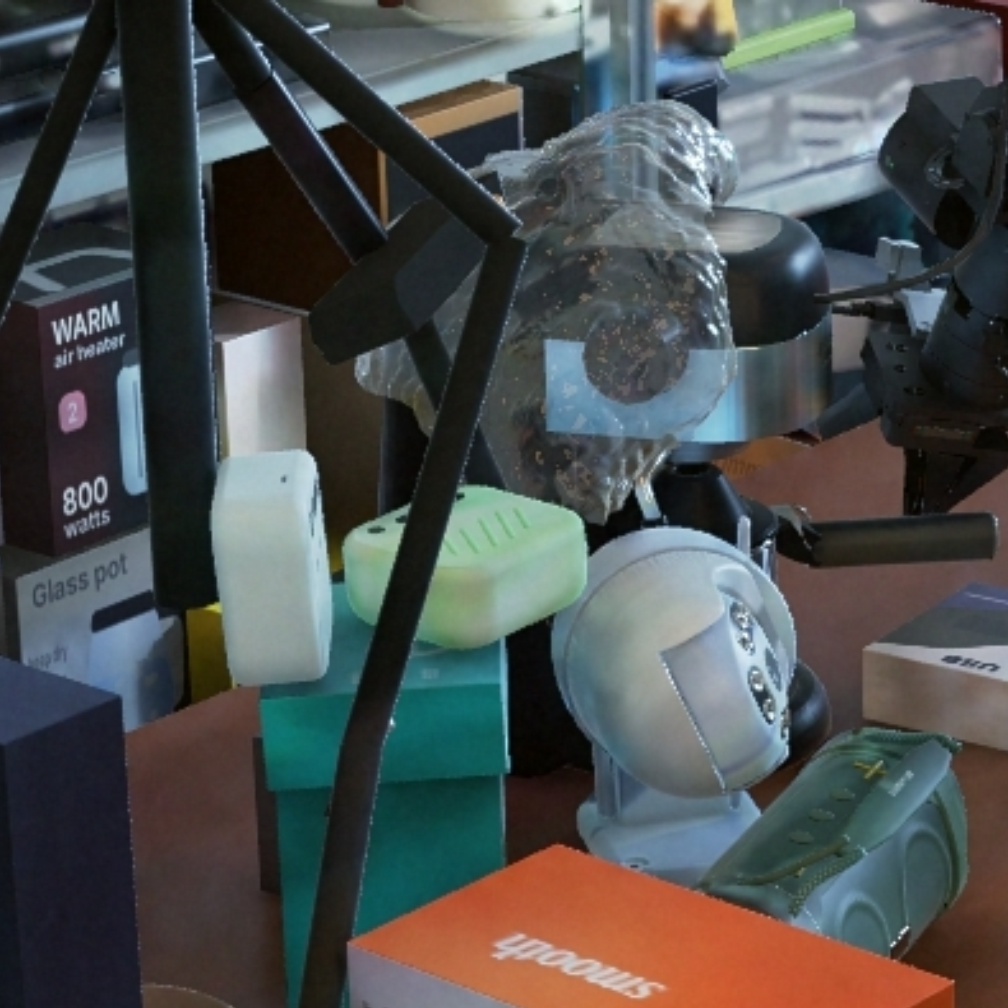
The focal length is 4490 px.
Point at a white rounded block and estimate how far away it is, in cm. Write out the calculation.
Pixel: (269, 644)
Edge pixels: (258, 454), (285, 683)
Size in pixels = √((285 - 258)² + (683 - 454)²) = 231 px
Physical size ≈ 10.2 cm
Distance = focal length · physical size / size in pixels = 4490 · 10.2 / 231 = 198.3 cm
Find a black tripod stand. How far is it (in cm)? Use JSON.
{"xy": [350, 327], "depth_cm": 197.5}
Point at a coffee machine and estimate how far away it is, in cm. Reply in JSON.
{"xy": [917, 532], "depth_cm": 230.3}
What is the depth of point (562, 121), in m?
4.237
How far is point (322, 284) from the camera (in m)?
3.851
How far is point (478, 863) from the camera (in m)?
1.987
